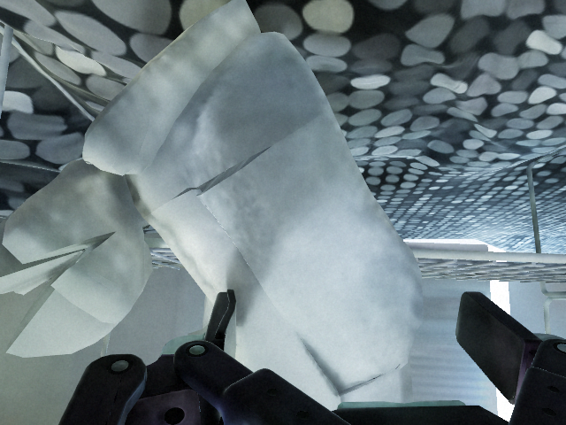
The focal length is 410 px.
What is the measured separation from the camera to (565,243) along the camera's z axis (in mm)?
1002

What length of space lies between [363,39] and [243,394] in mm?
234

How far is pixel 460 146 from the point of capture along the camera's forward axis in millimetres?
451

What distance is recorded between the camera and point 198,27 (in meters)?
0.17

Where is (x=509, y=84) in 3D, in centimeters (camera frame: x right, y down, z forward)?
(17.3, -9.8, 31.5)

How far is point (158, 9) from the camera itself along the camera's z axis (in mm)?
246

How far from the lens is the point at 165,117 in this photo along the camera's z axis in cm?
15.7

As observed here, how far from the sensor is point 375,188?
2.106ft

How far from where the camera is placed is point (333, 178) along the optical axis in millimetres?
145

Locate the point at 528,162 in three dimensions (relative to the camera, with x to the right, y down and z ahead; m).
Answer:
(0.324, -0.066, 0.545)

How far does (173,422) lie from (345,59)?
0.824 feet

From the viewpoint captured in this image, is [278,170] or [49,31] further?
[49,31]

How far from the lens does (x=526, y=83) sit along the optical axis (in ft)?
1.04

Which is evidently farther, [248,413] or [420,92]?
[420,92]

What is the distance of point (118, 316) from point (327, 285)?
3.33 inches

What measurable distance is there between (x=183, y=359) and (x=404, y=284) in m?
0.08

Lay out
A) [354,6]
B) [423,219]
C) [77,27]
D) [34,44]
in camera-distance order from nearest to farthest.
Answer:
1. [354,6]
2. [77,27]
3. [34,44]
4. [423,219]
